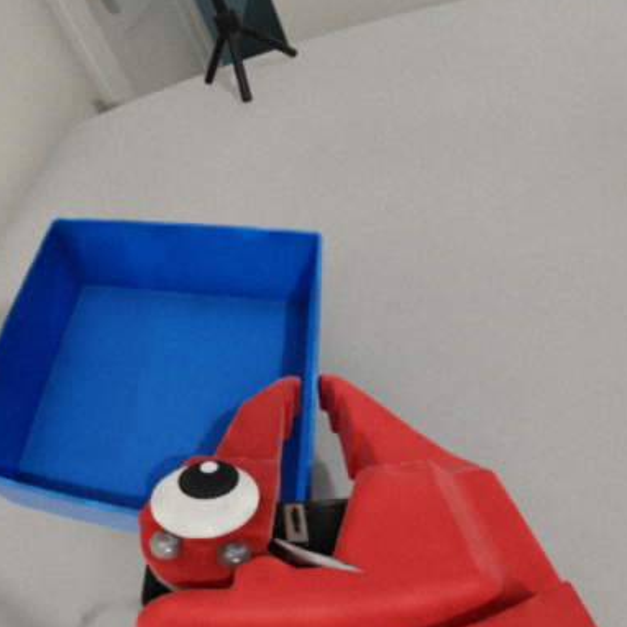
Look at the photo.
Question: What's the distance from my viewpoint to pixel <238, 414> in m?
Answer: around 0.124 meters

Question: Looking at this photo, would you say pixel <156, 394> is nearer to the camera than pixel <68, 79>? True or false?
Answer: true

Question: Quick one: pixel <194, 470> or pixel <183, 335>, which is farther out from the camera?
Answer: pixel <183, 335>

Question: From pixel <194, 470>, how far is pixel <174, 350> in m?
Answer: around 0.129 meters

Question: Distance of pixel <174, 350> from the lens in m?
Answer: around 0.193 meters

